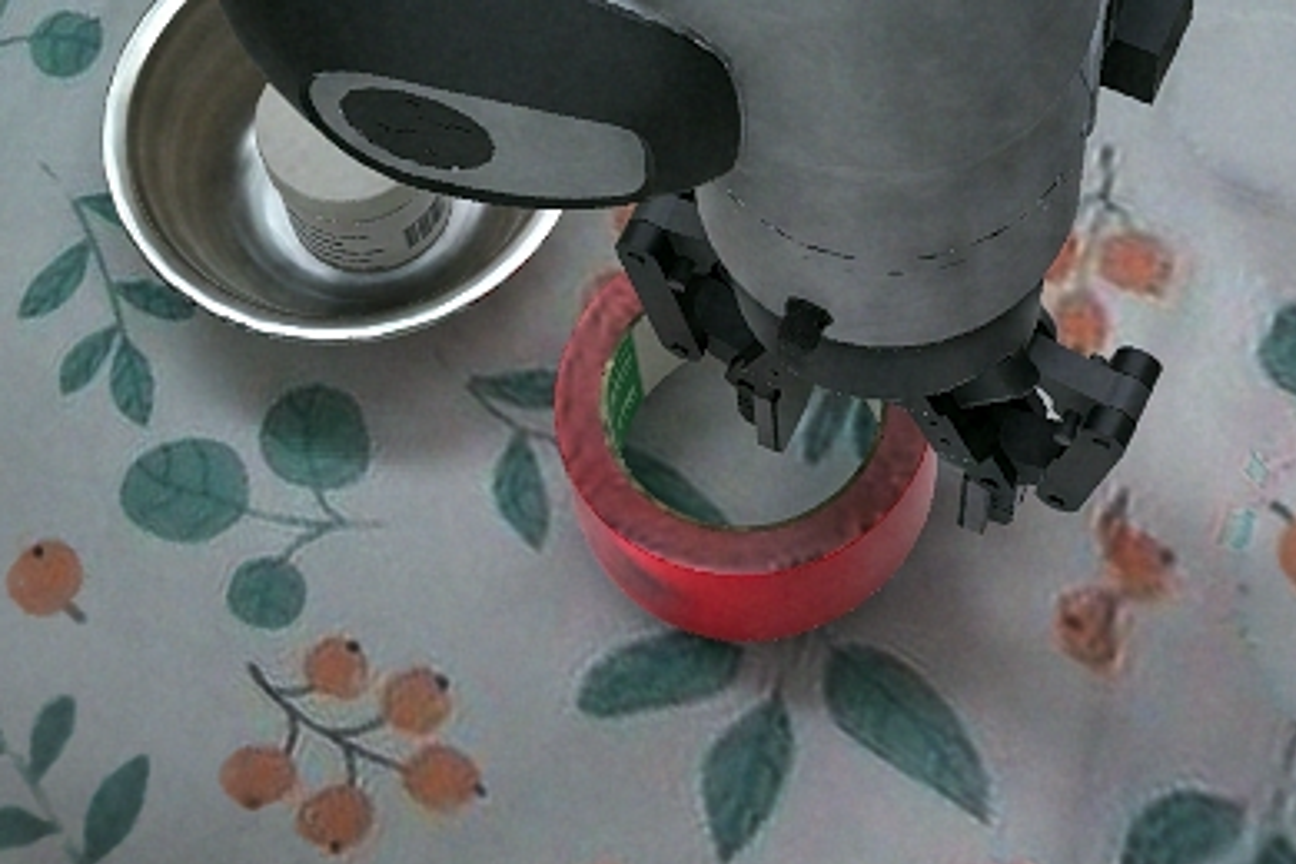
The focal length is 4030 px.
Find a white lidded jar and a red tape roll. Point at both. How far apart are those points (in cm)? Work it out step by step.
White lidded jar: at (420, 224), depth ≈ 113.4 cm
Red tape roll: at (772, 586), depth ≈ 107.1 cm
Offset in the image plane ≈ 14.2 cm
Depth offset = 113.4 - 107.1 = 6.3 cm
Total distance = √(offset in the image plane² + depth offset²) = √(14.2² + 6.3²) = 15.5 cm
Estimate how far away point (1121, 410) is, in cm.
96.9
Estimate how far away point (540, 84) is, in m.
0.786
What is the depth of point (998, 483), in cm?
102.3
